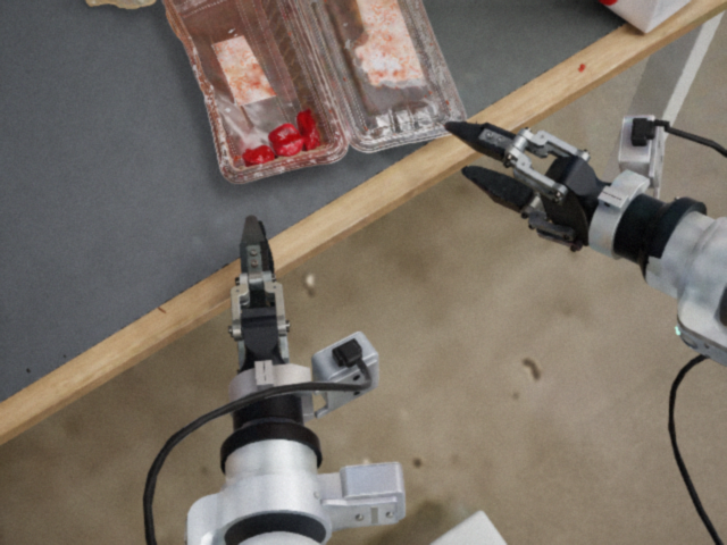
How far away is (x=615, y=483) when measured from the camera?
1924 mm

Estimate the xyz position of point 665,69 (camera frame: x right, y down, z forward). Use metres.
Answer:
(0.331, -0.223, 1.705)

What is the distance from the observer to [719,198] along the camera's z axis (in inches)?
81.81

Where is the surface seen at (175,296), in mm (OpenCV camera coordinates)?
(-143, 19, 1182)

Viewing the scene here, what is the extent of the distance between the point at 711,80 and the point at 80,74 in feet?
3.779

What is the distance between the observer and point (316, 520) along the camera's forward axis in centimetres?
100.4

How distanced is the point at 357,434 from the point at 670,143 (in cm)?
59.5

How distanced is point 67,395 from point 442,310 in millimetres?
898

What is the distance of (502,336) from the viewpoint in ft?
6.497

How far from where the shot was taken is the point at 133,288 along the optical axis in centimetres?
117.8

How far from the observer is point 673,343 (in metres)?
1.998

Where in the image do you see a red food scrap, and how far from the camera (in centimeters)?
(285, 143), 121.5 centimeters

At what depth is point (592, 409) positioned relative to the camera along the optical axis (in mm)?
1956

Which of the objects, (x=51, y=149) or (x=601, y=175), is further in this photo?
(x=601, y=175)

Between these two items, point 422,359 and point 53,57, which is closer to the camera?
point 53,57

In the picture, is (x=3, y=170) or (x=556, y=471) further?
(x=556, y=471)

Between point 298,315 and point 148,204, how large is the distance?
774 millimetres

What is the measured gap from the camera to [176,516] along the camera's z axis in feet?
6.108
